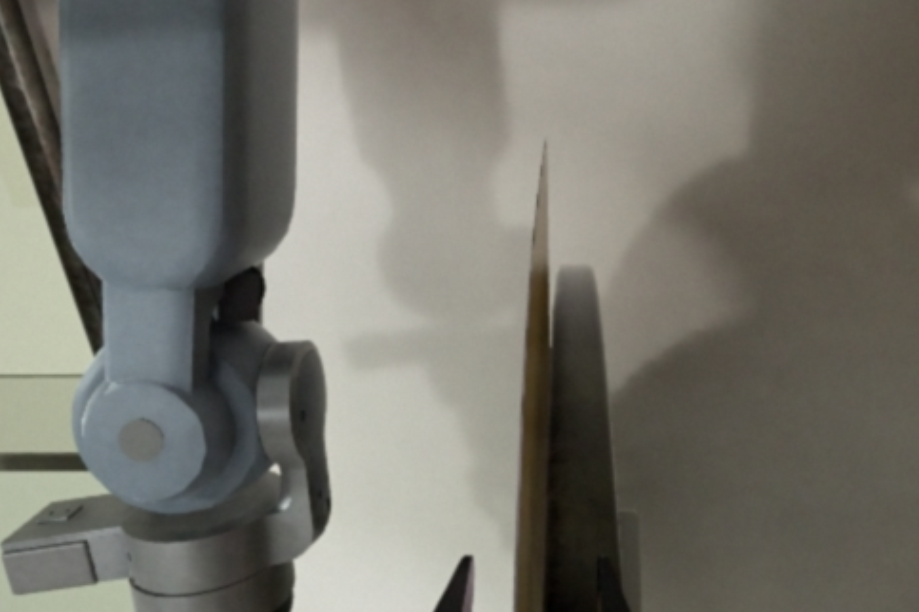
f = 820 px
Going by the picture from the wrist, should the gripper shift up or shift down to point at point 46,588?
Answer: down
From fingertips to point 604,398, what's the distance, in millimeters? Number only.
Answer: 91
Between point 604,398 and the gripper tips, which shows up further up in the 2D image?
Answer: point 604,398
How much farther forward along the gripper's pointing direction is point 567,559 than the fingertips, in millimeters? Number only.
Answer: 28
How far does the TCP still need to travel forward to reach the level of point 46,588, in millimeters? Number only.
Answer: 178
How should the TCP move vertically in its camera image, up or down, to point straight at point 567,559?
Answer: down
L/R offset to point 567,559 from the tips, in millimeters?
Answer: right 5
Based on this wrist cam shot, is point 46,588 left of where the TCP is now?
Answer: yep
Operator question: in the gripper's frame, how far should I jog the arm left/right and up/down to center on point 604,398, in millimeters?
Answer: right 15, down 29
